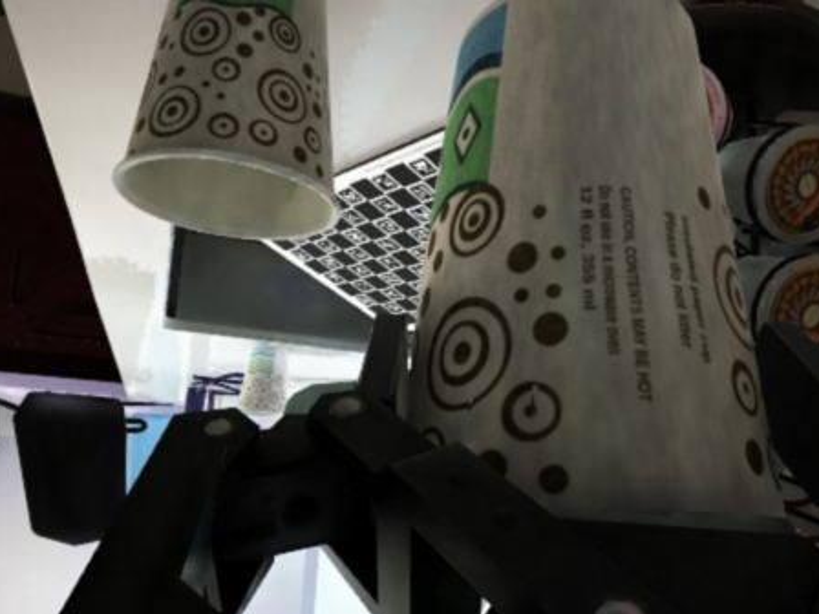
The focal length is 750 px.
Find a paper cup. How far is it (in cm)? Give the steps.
Location: (265, 63)
Opposite edges: (135, 119), (330, 119)
Size in the image = 330 - 135 = 195 px
Physical size: about 7.3 cm
Distance = focal length * physical size / size in the image = 750 * 7.3 / 195 = 28.1 cm
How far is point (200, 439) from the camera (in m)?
0.107
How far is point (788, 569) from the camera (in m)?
0.090
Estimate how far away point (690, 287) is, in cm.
13.5
